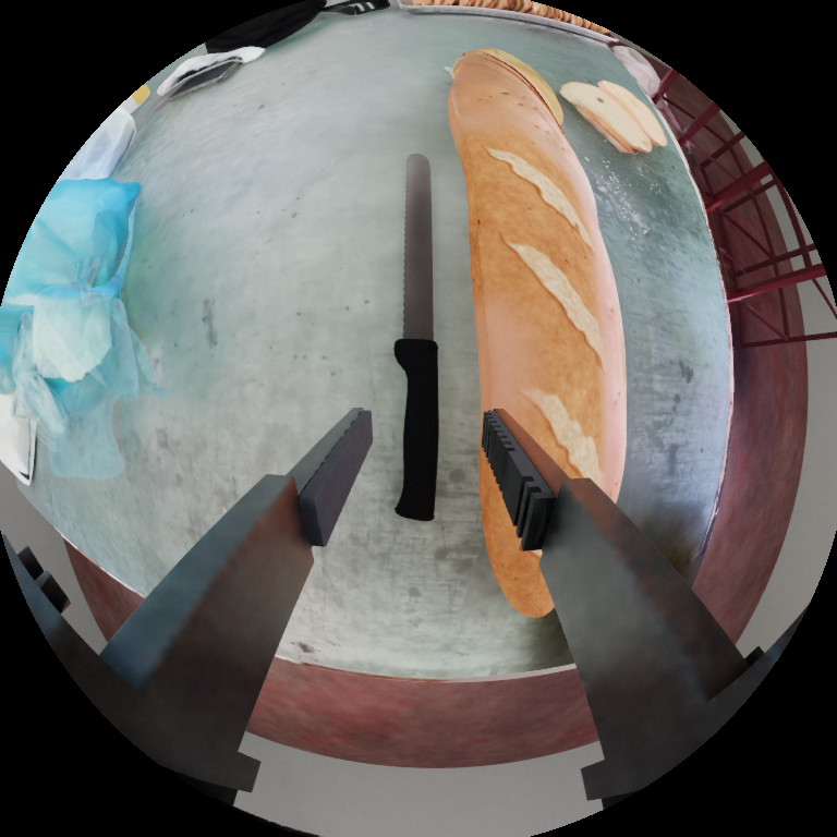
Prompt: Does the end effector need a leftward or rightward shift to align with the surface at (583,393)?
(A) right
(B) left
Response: (A)

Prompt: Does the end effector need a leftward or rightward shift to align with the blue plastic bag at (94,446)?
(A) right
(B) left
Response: (B)

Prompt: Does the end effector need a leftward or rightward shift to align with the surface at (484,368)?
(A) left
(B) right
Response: (B)

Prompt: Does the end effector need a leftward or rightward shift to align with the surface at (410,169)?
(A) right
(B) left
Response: (B)

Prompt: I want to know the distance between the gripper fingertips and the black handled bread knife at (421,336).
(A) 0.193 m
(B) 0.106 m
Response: (B)

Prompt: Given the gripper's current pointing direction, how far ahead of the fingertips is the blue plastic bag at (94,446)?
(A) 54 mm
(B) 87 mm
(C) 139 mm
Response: (A)

